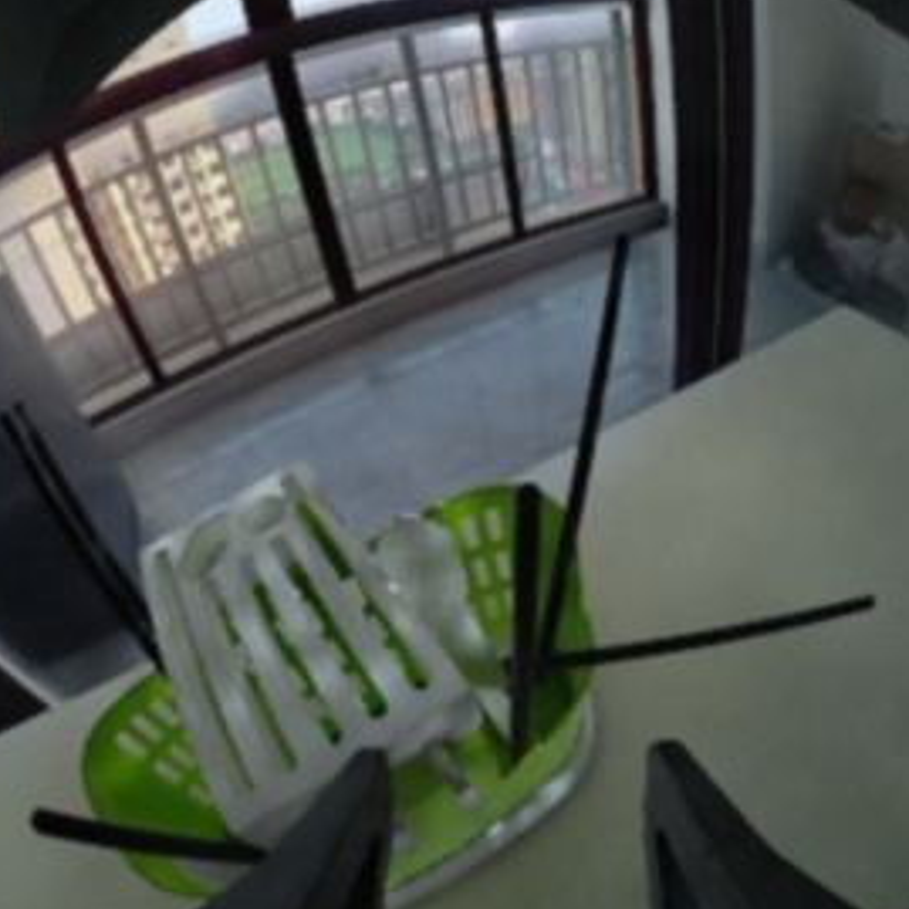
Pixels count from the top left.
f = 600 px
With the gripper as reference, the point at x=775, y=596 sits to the right.
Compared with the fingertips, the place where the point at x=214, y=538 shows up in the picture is higher.
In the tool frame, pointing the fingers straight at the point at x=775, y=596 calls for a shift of 17.6cm right and 13.7cm down.
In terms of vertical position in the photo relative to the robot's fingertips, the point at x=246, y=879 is further down.
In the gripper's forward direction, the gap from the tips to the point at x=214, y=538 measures 11.6cm.
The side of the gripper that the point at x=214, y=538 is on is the left.
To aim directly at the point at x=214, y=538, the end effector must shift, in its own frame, down.
